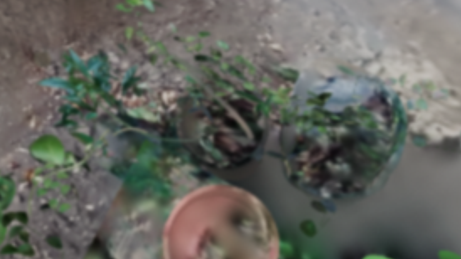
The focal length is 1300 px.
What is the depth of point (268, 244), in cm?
266.2
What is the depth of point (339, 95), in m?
3.036
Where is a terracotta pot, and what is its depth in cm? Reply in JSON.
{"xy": [216, 234], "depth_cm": 265.5}
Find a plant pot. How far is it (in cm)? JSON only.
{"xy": [241, 153], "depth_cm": 297.2}
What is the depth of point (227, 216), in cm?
267.5
